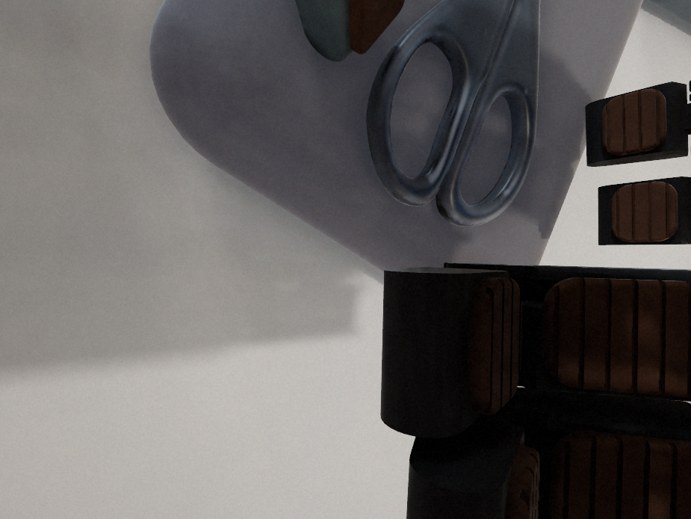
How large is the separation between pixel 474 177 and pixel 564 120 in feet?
0.151

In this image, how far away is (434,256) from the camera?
0.413 ft

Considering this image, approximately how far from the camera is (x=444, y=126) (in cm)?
10.8

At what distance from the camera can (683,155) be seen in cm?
11.1

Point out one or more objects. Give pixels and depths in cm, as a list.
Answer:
- scissors (486, 43): 10.6 cm

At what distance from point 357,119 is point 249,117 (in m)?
0.028

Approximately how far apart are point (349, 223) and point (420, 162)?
0.091 ft

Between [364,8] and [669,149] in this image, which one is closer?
[364,8]

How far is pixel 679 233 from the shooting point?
10.5 centimetres

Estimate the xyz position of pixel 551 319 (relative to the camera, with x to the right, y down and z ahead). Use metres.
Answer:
(0.033, 0.010, 0.060)

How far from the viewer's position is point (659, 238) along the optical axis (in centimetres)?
10.7

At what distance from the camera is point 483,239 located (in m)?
0.128

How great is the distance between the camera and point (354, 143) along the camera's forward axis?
0.335ft

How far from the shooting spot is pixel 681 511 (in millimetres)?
56

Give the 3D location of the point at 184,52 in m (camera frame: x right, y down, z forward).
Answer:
(-0.037, -0.048, 0.089)

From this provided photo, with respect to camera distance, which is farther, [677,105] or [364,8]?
[677,105]

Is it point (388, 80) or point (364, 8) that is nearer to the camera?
point (364, 8)

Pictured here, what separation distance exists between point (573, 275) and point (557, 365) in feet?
0.049
